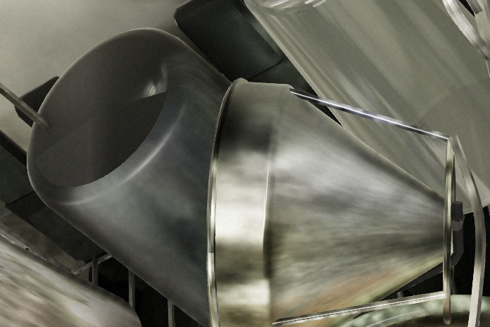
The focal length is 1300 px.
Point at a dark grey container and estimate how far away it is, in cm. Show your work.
Position in the image: (89, 167)
Edge pixels: (59, 215), (189, 46)
Apparent size = sqrt((189 - 59)**2 + (215 - 46)**2) = 213 px
Physical size ~ 8.2 cm
Depth = focal length * physical size / apparent size = 1300 * 8.2 / 213 = 50.0 cm
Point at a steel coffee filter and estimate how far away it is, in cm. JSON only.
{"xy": [291, 276], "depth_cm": 40.1}
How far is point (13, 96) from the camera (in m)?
0.509
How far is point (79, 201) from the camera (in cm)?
49.3
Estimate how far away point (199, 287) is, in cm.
53.3
